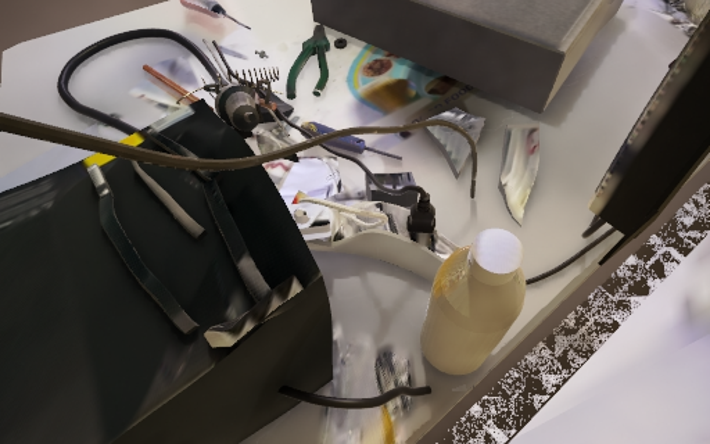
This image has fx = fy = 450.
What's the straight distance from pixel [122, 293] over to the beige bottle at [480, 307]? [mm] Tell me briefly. Roughly 229mm.
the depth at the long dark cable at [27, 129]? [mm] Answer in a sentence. It's roughly 126mm from the lens.
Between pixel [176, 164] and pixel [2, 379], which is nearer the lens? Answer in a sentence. Pixel [176, 164] is closer.
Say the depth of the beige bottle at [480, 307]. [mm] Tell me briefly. Close to 274mm.
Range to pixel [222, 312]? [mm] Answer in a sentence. Pixel [222, 312] sits about 282mm away.
